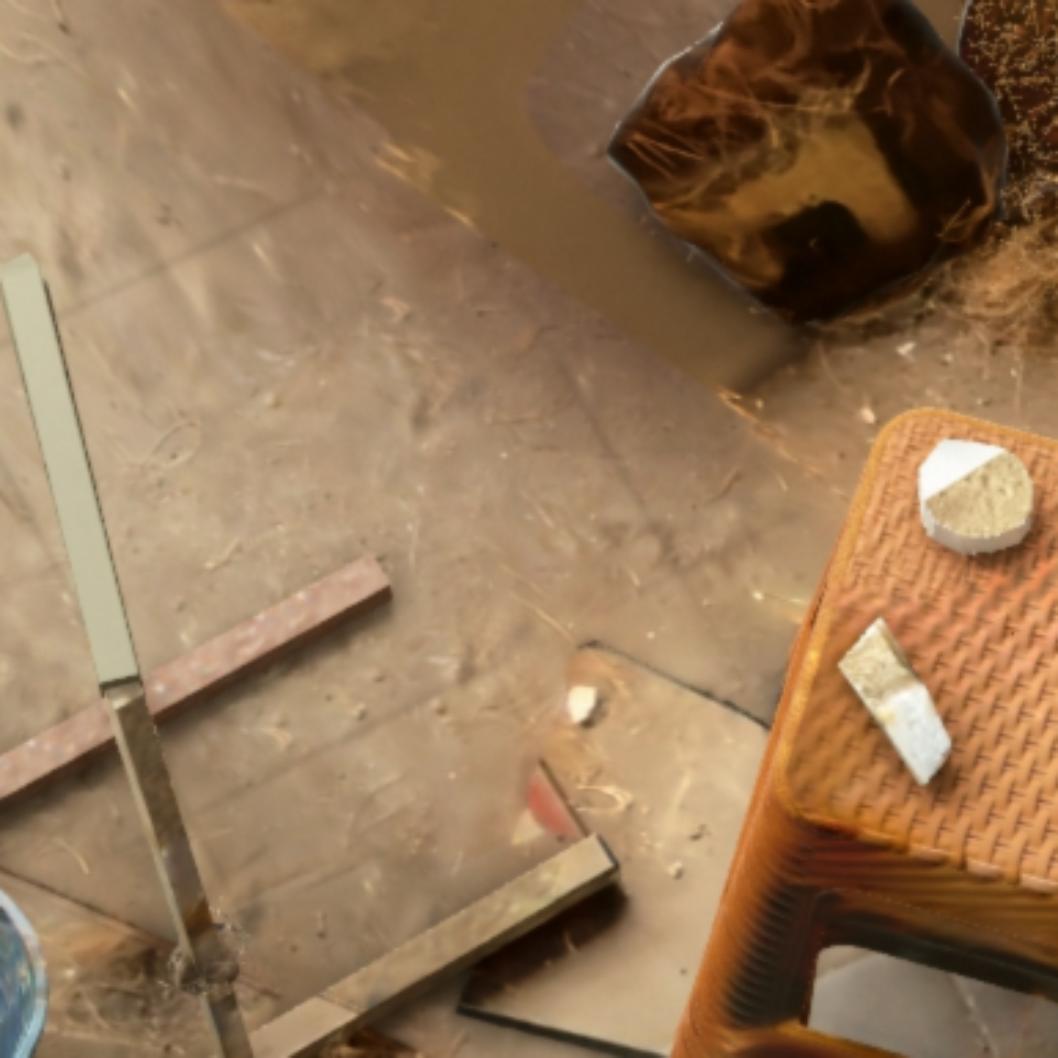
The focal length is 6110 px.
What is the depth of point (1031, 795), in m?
3.775
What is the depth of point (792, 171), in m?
4.482
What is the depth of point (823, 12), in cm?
451.8
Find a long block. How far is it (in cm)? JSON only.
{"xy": [924, 729], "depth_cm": 375.6}
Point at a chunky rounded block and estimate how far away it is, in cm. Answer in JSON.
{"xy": [987, 493], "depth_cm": 382.3}
